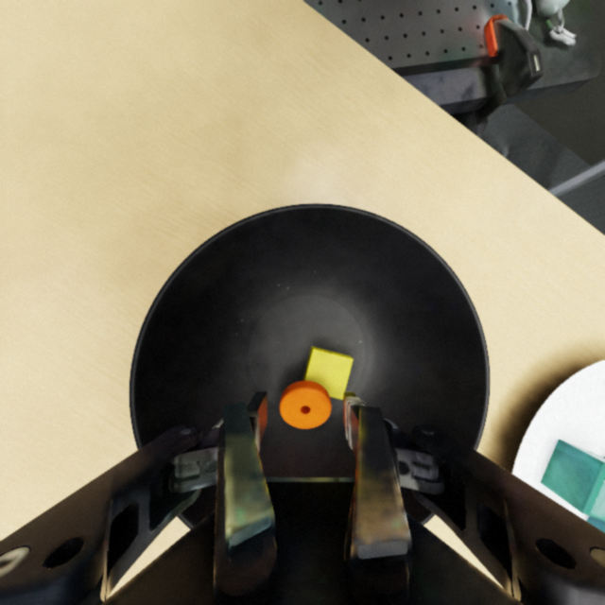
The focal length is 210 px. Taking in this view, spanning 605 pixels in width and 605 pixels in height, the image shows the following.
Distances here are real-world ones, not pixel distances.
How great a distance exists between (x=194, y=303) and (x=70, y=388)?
0.409 ft

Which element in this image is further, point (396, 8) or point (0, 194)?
point (396, 8)

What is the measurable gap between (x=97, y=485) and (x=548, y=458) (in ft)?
1.007

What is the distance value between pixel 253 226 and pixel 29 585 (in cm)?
11.2

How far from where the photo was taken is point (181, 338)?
11.9cm

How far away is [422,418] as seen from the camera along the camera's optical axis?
13.5 cm

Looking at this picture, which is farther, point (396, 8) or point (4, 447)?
point (396, 8)

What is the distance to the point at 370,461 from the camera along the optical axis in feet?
0.201

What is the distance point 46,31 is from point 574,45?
617 mm

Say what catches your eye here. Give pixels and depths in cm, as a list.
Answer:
- yellow block (323, 372): 15.3 cm
- green block (581, 480): 16.0 cm
- chair (576, 181): 30.7 cm
- orange disc (312, 402): 14.3 cm

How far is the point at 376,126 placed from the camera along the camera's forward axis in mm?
171

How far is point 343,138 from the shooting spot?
16.9 cm

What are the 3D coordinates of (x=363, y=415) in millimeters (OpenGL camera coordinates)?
(25, -47, -88)

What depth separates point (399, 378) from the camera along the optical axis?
15.5cm

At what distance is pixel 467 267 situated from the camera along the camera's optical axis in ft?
0.583

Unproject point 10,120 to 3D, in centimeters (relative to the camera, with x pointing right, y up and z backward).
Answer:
(-20.5, 12.8, -14.8)

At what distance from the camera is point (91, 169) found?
15.3 centimetres

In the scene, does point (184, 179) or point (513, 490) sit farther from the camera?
point (184, 179)
